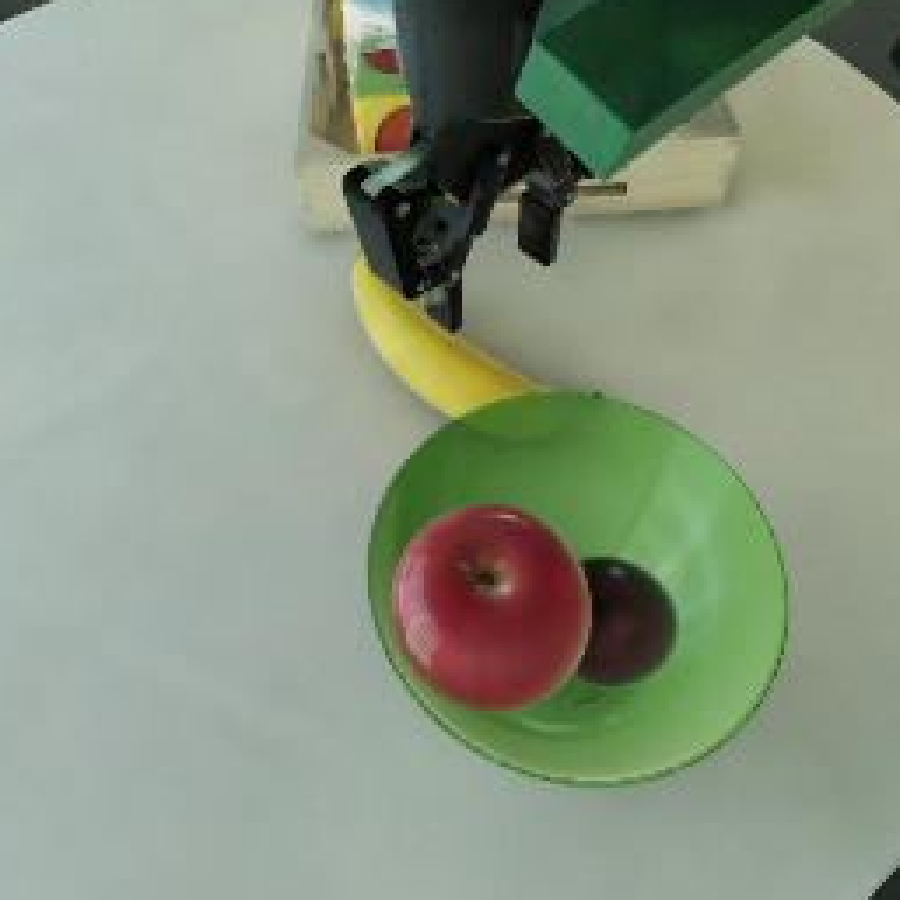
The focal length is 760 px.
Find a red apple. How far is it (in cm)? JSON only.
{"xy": [513, 621], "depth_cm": 25.5}
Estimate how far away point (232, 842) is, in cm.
31.0
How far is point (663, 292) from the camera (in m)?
0.469
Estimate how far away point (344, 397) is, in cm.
44.0
